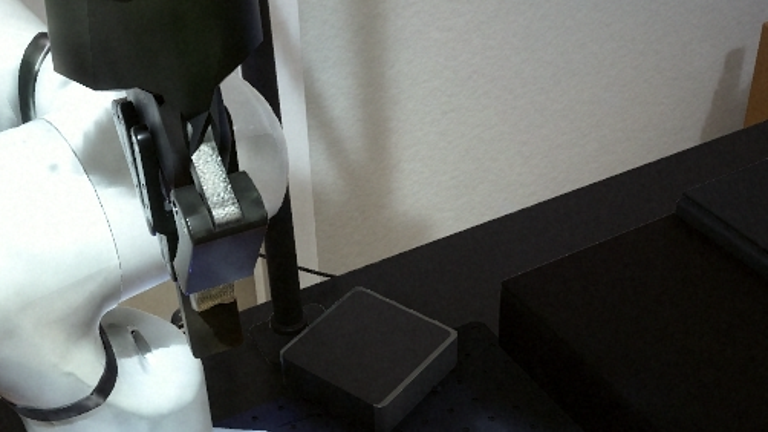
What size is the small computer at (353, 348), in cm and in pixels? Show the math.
True size ≈ 12.4 cm
Endpoints: (309, 324), (429, 391)
Apparent size = √((429 − 309)² + (391 − 324)²) = 137 px
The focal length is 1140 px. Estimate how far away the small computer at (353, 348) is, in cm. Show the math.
Distance = focal length × true size / apparent size = 1140 × 12.4 / 137 = 103.2 cm
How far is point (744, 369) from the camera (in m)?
0.891
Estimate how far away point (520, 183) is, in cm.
194.5
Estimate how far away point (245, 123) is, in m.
0.611
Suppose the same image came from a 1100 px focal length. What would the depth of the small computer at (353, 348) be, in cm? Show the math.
Distance = focal length × true size / apparent size = 1100 × 12.4 / 137 = 99.6 cm
